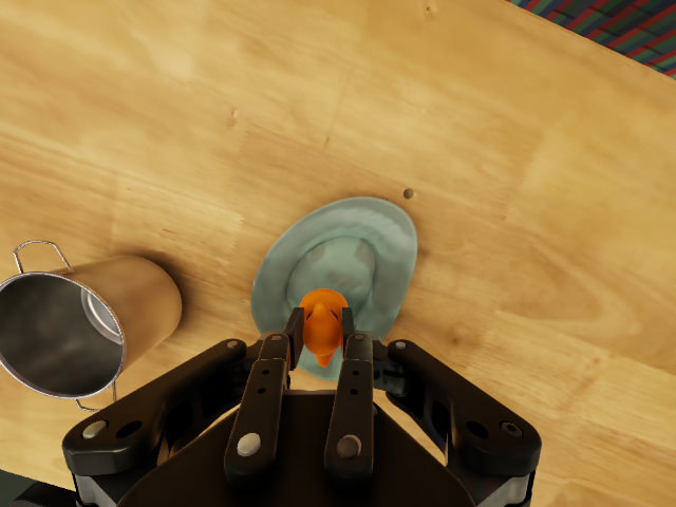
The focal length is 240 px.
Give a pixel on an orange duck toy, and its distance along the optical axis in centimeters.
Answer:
(321, 338), 13.8 centimeters

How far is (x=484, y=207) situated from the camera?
0.702ft

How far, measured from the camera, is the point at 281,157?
0.681 ft

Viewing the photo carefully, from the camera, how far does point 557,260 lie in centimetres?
22.3

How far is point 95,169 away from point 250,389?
0.252m

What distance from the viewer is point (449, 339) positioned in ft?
0.787

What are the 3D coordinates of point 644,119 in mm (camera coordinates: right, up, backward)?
(249, 108, -199)

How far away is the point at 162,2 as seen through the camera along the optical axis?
7.32 inches

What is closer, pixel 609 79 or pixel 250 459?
pixel 250 459

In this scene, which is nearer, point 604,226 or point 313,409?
point 313,409

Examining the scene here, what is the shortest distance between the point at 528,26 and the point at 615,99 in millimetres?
92

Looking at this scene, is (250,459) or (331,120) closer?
(250,459)

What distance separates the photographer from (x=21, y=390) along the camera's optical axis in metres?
0.257

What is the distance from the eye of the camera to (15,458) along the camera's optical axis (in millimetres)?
275

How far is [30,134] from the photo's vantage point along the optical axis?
20.6 centimetres

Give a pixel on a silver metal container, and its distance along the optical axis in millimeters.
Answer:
(101,316), 236 millimeters

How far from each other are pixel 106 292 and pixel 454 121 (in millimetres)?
292

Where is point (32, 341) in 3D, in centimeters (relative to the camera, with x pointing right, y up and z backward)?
(-23.7, -6.8, -19.0)

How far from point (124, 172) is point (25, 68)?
103 mm
